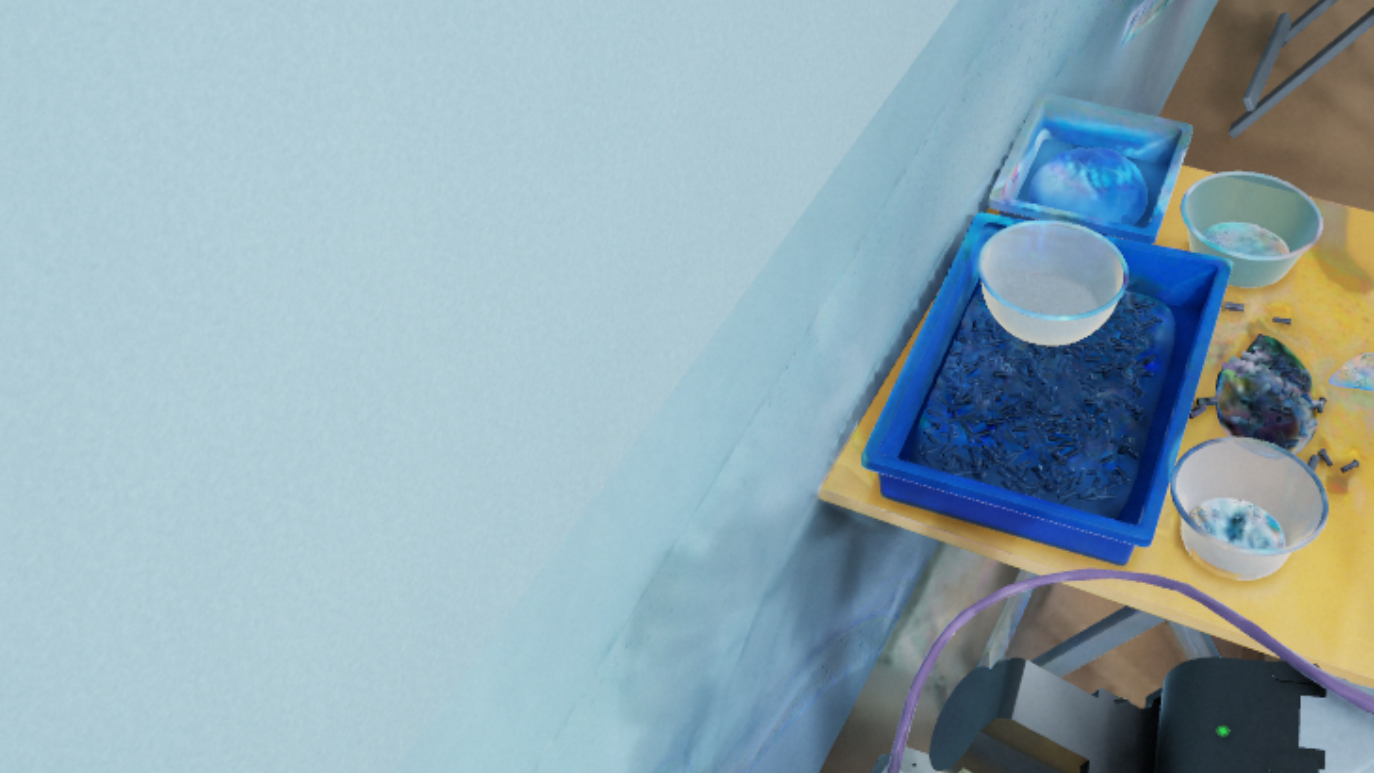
Prompt: 0.05 m of clearance, enough for the translucent round container at pixel [1284, 479]?
Options: No | Yes
Response: No

Prompt: Can you tell me which is farther away, the translucent round container at pixel [1284, 479] or the pale tub at pixel [1244, 189]?
Options: the translucent round container | the pale tub
Response: the pale tub

